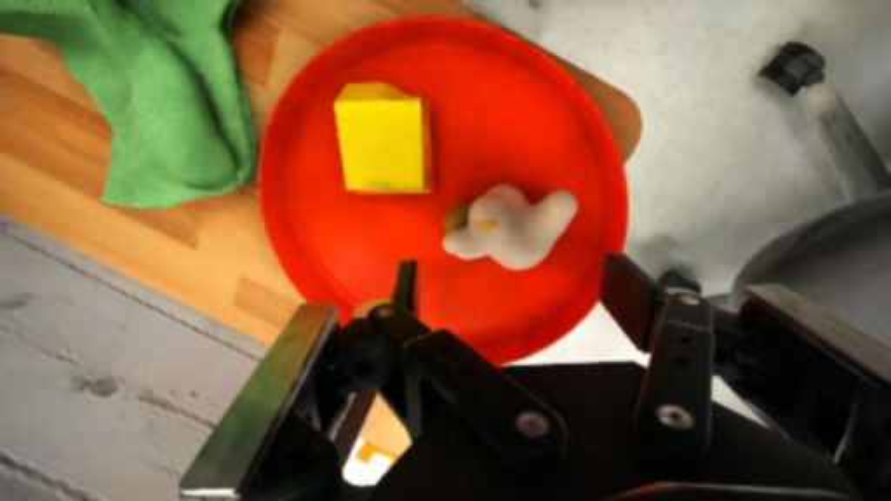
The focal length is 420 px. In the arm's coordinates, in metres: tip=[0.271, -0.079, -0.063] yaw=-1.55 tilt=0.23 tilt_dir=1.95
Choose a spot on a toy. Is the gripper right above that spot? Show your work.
Toy: at (491, 225)
Where the gripper would land: (509, 248)
Gap right in the picture ≈ -0.008 m
Gap up in the picture ≈ 0.013 m
Picture right, in the arm's axes = (cos(yaw), sin(yaw)) = (cos(-1.55), sin(-1.55)) = (0.021, -1.000)
Picture up, in the arm's axes = (-sin(yaw), cos(yaw)) = (1.000, 0.021)
Move = gap right × picture right + gap up × picture up = -0.008 × (0.021, -1.000) + 0.013 × (1.000, 0.021) = (0.013, 0.008) m
Target = tip + move = (0.271, -0.079) + (0.013, 0.008) = (0.284, -0.071) m
Length of the move = √(0.013² + 0.008²) = 0.015 m
Lined up (within 0.02 m)? 0.015 < 0.02, so yes
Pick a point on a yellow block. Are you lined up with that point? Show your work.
Yellow block: at (373, 141)
Where the gripper would land: (509, 248)
Gap right in the picture ≈ -0.065 m
Gap up in the picture ≈ 0.044 m
Picture right, in the arm's axes = (cos(yaw), sin(yaw)) = (cos(-1.55), sin(-1.55)) = (0.021, -1.000)
Picture up, in the arm's axes = (-sin(yaw), cos(yaw)) = (1.000, 0.021)
Move = gap right × picture right + gap up × picture up = -0.065 × (0.021, -1.000) + 0.044 × (1.000, 0.021) = (0.043, 0.066) m
Target = tip + move = (0.271, -0.079) + (0.043, 0.066) = (0.314, -0.013) m
Length of the move = √(0.043² + 0.066²) = 0.079 m
Lined up (within 0.02 m)? 0.079 ≥ 0.02, so no
